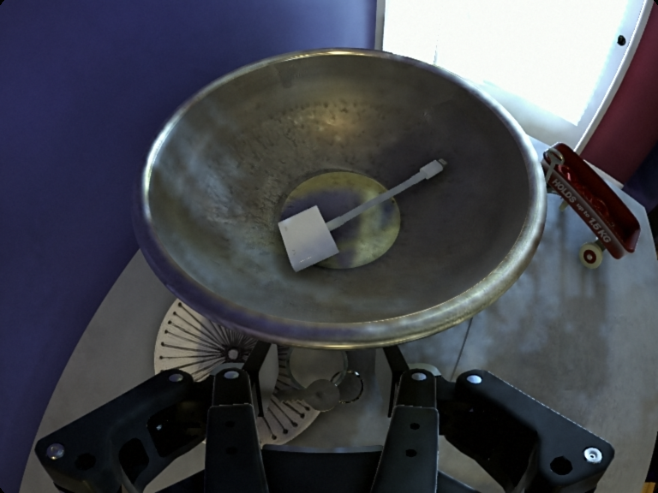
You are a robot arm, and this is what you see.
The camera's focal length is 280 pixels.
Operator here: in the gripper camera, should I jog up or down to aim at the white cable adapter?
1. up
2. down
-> 1. up
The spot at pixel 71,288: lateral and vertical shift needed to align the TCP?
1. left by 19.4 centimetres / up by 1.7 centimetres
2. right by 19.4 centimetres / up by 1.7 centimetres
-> 1. left by 19.4 centimetres / up by 1.7 centimetres
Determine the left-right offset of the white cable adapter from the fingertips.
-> left by 1.4 centimetres
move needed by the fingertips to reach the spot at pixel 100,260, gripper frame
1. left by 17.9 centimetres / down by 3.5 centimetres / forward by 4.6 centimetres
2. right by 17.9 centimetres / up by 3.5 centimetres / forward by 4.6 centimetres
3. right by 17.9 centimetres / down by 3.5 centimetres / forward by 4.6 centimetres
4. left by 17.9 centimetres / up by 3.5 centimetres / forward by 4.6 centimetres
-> 4. left by 17.9 centimetres / up by 3.5 centimetres / forward by 4.6 centimetres
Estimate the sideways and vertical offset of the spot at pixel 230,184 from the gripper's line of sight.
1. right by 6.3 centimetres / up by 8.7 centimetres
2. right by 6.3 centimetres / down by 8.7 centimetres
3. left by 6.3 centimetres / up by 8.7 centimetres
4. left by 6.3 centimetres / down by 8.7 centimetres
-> 3. left by 6.3 centimetres / up by 8.7 centimetres
